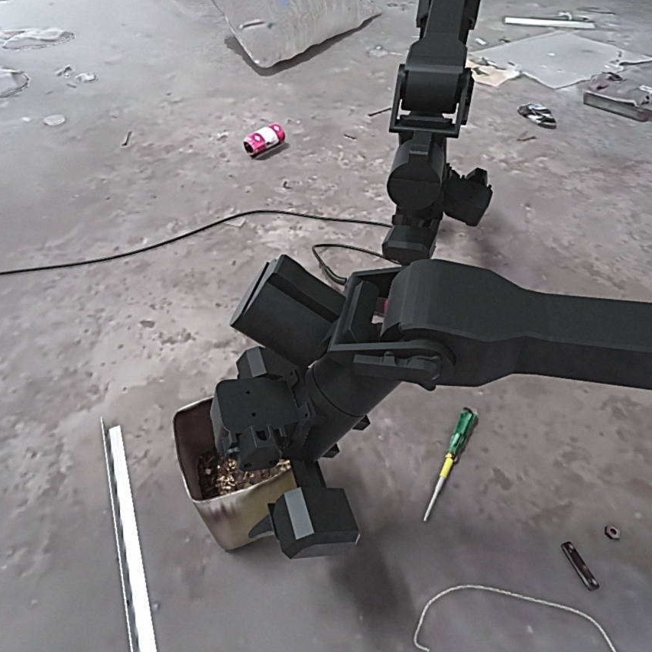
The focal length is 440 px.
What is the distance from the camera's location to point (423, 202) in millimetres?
488

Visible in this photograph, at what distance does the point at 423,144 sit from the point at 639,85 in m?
1.31

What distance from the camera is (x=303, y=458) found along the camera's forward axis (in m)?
0.35

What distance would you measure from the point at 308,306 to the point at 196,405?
250mm

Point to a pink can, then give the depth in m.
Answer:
[274, 137], 1.142 m

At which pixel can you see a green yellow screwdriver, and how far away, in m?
[462,429], 0.605 m

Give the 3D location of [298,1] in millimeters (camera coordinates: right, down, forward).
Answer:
(-99, -1161, 1563)

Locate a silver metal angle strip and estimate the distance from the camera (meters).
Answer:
(128,539), 0.527 meters

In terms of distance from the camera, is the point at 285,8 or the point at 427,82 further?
the point at 285,8

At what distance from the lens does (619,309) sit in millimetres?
256

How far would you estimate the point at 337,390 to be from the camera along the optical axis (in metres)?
0.32

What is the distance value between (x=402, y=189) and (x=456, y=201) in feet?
0.35

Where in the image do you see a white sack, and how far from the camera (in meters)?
[280, 21], 1.508 meters

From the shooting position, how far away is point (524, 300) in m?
0.27

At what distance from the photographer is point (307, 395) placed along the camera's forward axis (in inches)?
13.03

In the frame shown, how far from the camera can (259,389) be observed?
33.6cm

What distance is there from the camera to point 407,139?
19.51 inches

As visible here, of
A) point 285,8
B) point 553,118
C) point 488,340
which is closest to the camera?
point 488,340

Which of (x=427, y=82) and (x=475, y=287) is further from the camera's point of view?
(x=427, y=82)

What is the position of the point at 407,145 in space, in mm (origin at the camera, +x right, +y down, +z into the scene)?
(89, -199, 489)

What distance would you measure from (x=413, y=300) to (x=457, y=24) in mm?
422
